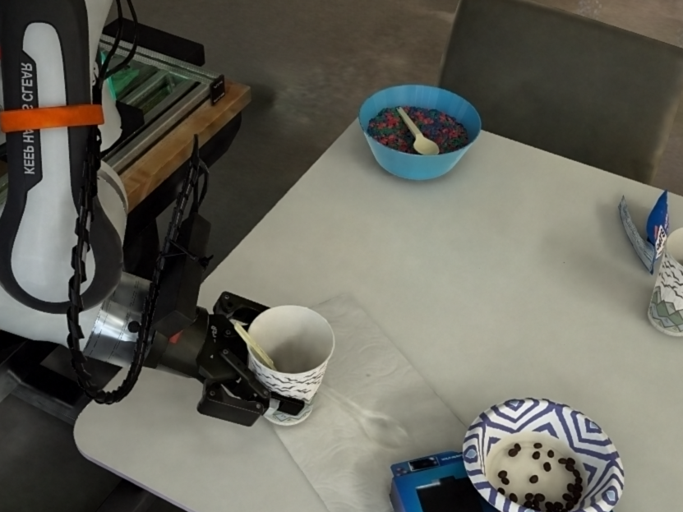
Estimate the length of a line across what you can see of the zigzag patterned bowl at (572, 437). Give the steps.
Actual size ≈ 15.1 cm
Opposite edges: (470, 426), (617, 500)
Size in the image = √((617 − 470)² + (500 − 426)²) = 165 px
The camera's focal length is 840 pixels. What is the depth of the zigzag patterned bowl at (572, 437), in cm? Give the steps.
Distance = focal length × actual size / size in the image = 840 × 15.1 / 165 = 76.9 cm
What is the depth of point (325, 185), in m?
1.190
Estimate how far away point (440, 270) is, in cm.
108.3
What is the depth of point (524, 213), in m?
1.170
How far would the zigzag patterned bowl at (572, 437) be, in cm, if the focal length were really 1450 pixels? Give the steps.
Distance = focal length × actual size / size in the image = 1450 × 15.1 / 165 = 132.7 cm
